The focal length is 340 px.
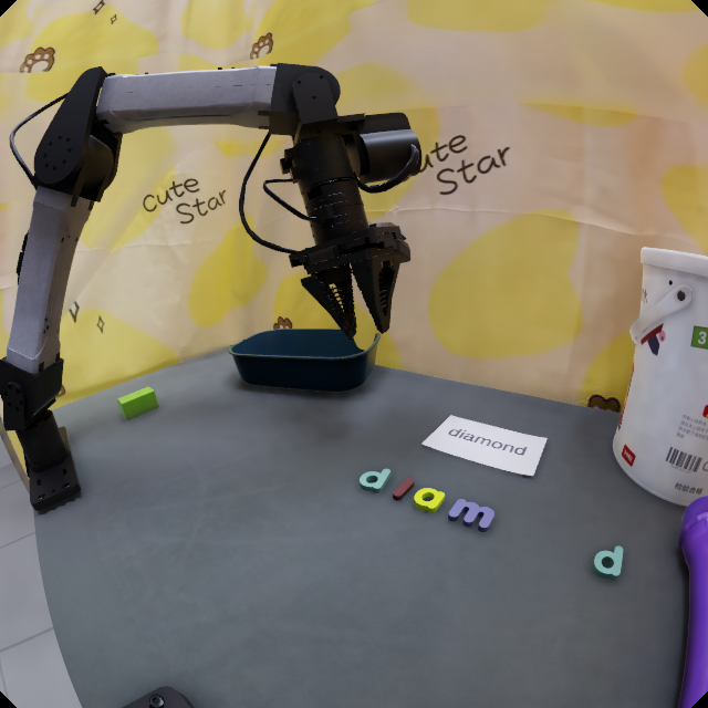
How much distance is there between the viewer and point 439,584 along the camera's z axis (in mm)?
193

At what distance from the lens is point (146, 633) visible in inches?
5.62

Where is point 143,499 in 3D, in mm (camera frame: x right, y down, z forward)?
(-219, 151, 281)

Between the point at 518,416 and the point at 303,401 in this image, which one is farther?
the point at 303,401

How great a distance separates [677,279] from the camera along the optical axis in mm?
185

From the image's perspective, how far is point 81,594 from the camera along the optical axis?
156 mm

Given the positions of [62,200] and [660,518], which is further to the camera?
[62,200]

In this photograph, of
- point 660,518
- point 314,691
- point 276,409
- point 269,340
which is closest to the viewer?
point 314,691

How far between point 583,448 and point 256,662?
1.240 ft

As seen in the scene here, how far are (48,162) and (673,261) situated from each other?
1.854 feet

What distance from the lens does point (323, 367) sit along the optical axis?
0.493 meters

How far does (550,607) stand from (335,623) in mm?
145

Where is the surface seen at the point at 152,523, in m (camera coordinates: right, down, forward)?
(-0.190, 0.160, 0.250)

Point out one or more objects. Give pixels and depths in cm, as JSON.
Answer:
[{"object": "yellow letter", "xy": [420, 495], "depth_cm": 28.0}, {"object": "green block", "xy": [147, 397], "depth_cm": 47.1}, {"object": "white word card", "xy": [467, 433], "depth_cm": 37.9}, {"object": "blue plastic tray", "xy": [281, 366], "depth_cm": 51.3}]

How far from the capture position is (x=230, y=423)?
17.32 inches

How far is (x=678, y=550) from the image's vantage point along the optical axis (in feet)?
0.493

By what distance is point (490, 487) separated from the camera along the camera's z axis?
0.286 metres

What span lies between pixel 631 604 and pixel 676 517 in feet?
0.392
